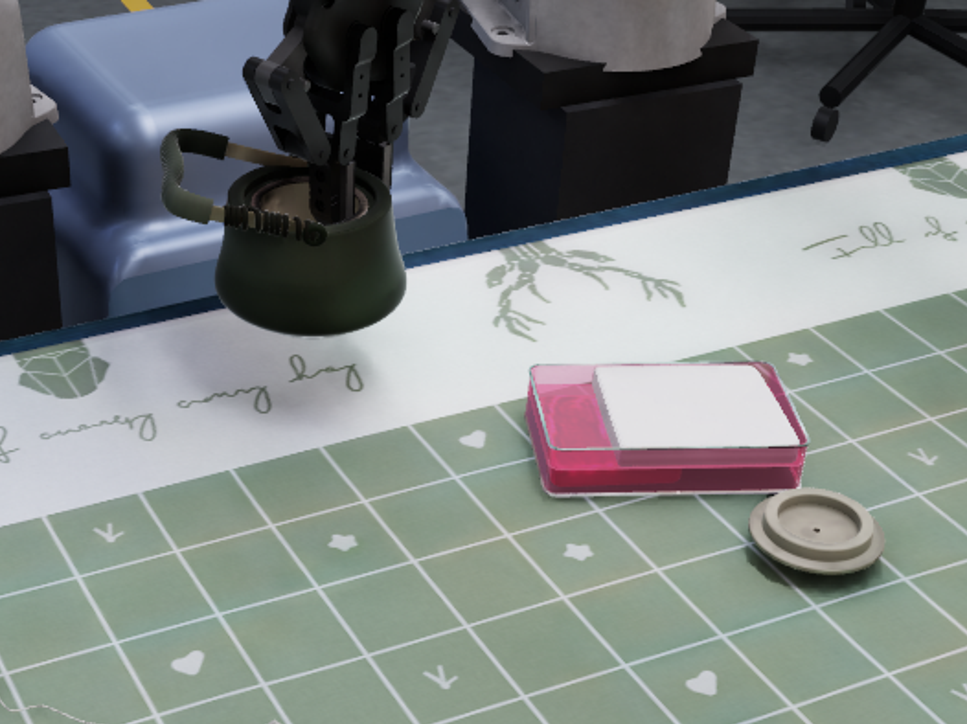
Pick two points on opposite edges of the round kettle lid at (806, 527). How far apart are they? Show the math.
Actual size ≈ 6.0 cm
Edges: (750, 514), (884, 547)
Size in the image = √((884 - 750)² + (547 - 514)²) = 138 px
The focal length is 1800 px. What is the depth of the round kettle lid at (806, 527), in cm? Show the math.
Distance = focal length · actual size / size in the image = 1800 · 6.0 / 138 = 78.3 cm
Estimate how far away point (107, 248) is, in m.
1.186
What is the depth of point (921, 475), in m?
0.875
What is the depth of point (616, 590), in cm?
79.9
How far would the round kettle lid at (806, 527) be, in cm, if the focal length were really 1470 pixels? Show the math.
Distance = focal length · actual size / size in the image = 1470 · 6.0 / 138 = 63.9 cm
